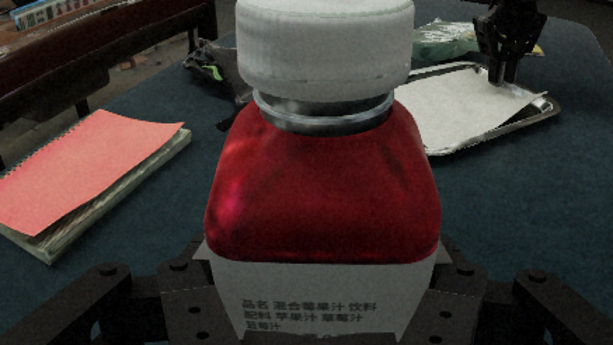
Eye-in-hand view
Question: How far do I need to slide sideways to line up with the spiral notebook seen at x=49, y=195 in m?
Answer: Probably 0.255 m left.

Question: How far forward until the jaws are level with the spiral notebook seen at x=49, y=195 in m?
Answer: It's 0.196 m.

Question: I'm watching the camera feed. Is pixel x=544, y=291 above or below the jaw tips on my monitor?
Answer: In the image, pixel x=544, y=291 is below the jaw tips.

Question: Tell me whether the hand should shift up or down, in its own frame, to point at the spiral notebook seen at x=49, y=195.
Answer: Move the gripper down.

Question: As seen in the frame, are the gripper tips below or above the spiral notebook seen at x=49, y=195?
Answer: In the frame, the gripper tips are below the spiral notebook seen at x=49, y=195.

